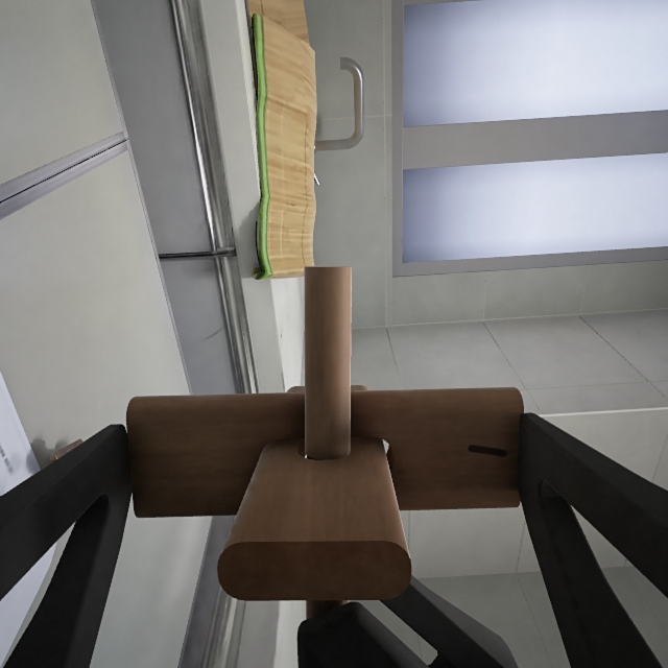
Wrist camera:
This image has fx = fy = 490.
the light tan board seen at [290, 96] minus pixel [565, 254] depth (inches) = -25.1
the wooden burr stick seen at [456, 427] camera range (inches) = 4.3
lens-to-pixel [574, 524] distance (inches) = 3.9
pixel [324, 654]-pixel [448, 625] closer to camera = pixel [324, 654]
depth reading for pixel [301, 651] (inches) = 4.1
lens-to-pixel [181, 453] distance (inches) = 4.3
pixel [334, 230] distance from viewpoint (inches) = 54.3
